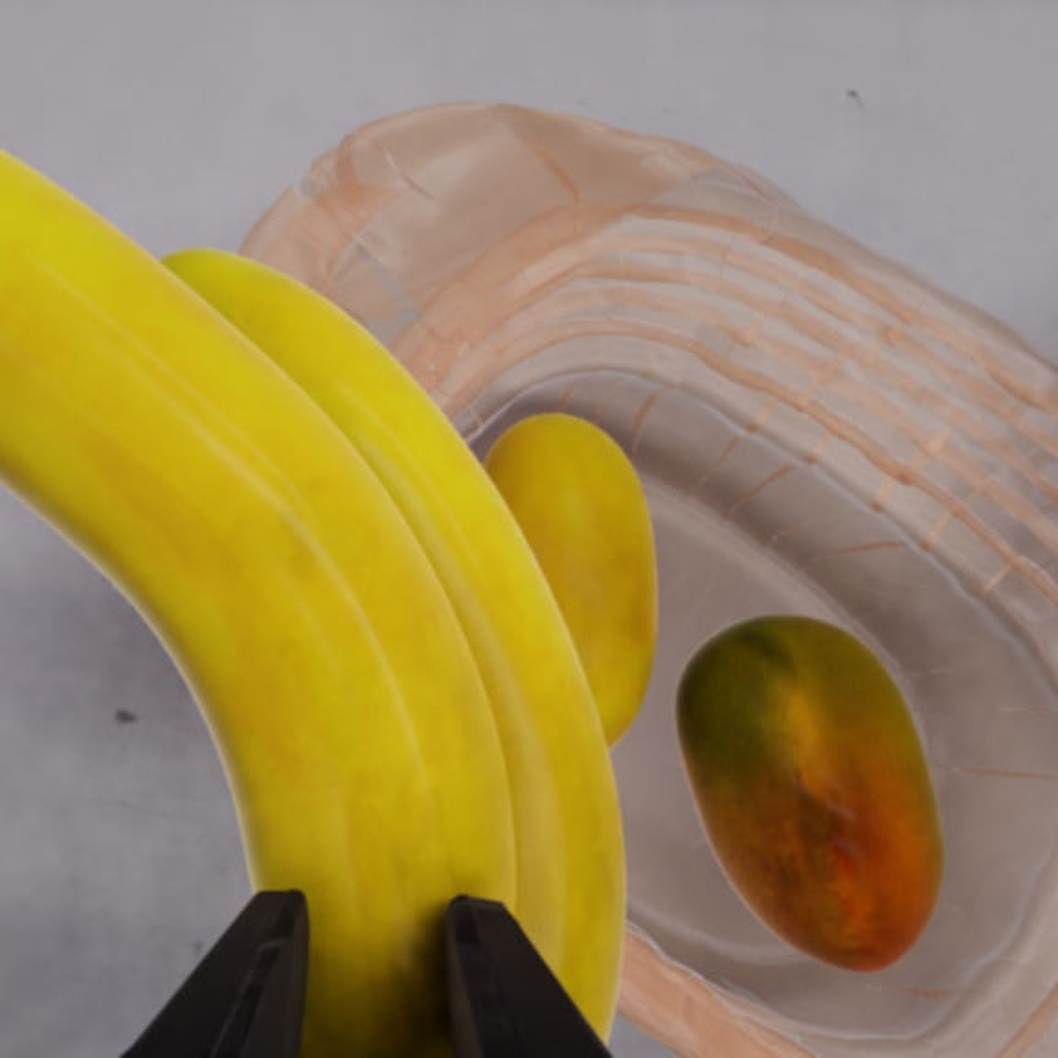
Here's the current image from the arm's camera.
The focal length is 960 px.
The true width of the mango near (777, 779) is 70 mm.
